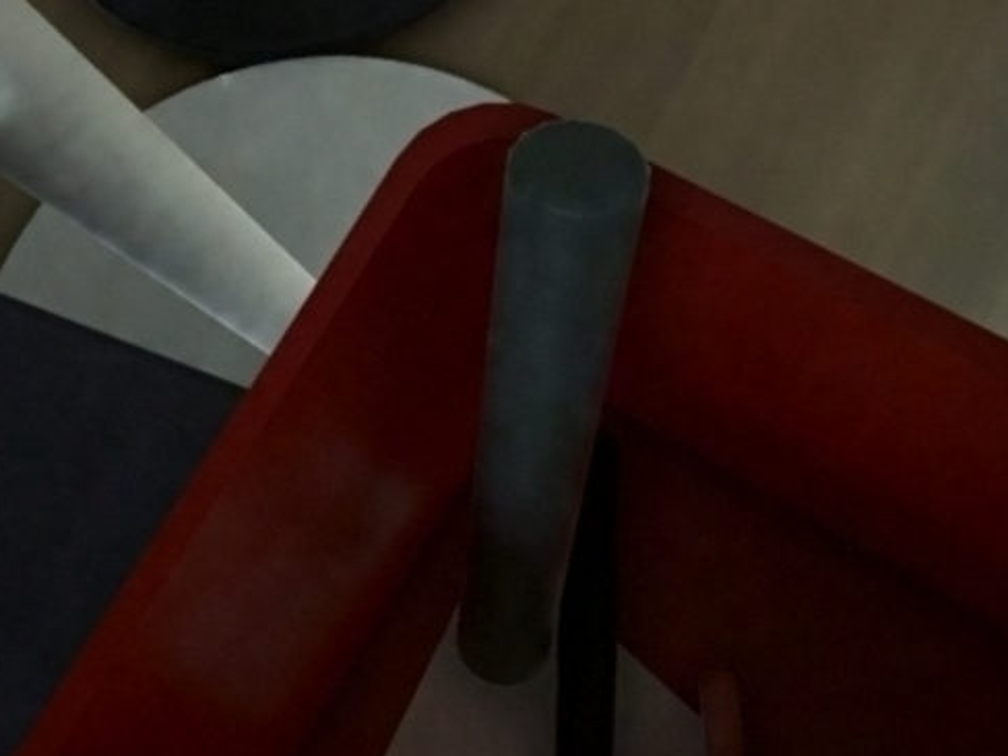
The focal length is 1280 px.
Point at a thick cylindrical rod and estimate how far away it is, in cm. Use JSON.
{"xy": [542, 414], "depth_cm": 16.1}
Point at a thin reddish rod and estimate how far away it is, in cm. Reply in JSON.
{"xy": [713, 693], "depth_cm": 20.9}
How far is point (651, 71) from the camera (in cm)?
68.3
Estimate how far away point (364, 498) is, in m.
0.194
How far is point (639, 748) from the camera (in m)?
0.216
